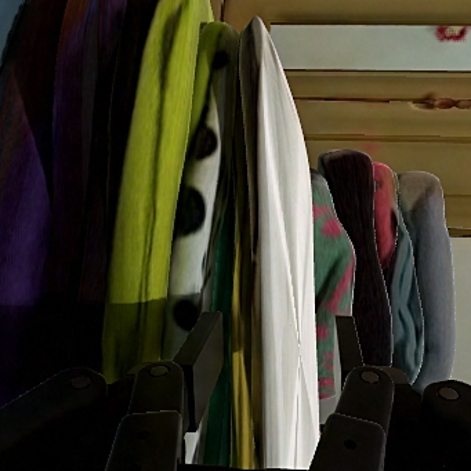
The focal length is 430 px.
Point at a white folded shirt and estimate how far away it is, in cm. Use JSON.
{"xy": [279, 166], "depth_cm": 22.8}
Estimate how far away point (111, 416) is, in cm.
10.5
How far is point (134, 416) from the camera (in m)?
0.088
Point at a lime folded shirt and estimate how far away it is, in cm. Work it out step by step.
Location: (148, 102)
Edge pixels: (107, 157), (182, 169)
Size in the image = sqrt((182 - 107)^2 + (169 - 157)^2) = 76 px
Real size: about 3.0 cm
Depth = focal length * real size / size in the image = 430 * 3.0 / 76 = 17.0 cm
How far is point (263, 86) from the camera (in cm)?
19.4
